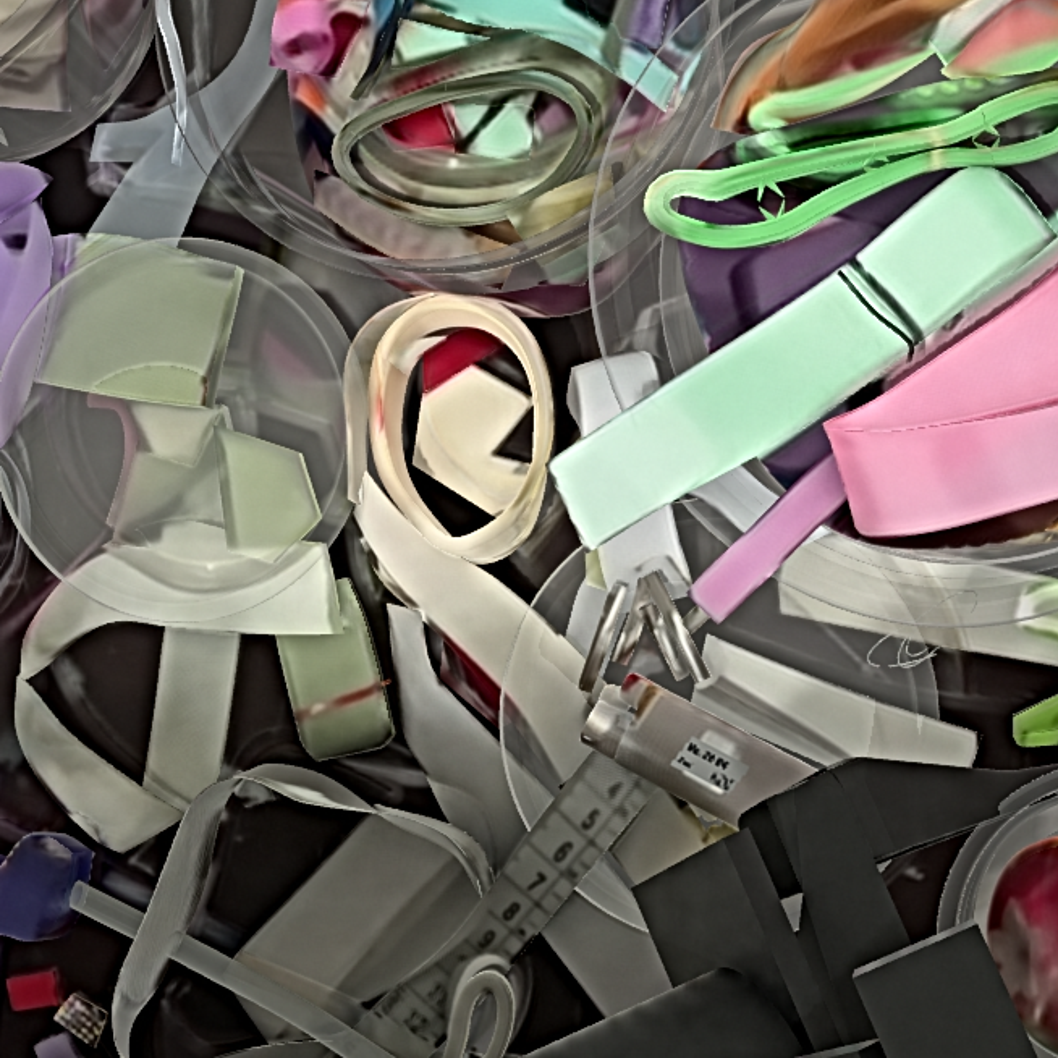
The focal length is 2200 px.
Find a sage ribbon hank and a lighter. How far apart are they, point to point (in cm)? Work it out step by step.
Sage ribbon hank: pixel (340, 727), depth ~ 60.7 cm
Lighter: pixel (727, 783), depth ~ 57.3 cm
Gap across the image ~ 10.5 cm
Depth gap = 60.7 - 57.3 = 3.4 cm
Distance = sqrt(gap across the image**2 + depth gap**2) = sqrt(10.5**2 + 3.4**2) = 11.0 cm
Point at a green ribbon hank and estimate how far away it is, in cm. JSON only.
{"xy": [816, 212], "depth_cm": 46.5}
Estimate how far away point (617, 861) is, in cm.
58.9
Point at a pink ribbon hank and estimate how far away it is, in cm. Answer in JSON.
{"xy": [1036, 444], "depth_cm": 47.0}
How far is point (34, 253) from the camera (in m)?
0.615
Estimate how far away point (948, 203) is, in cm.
47.0
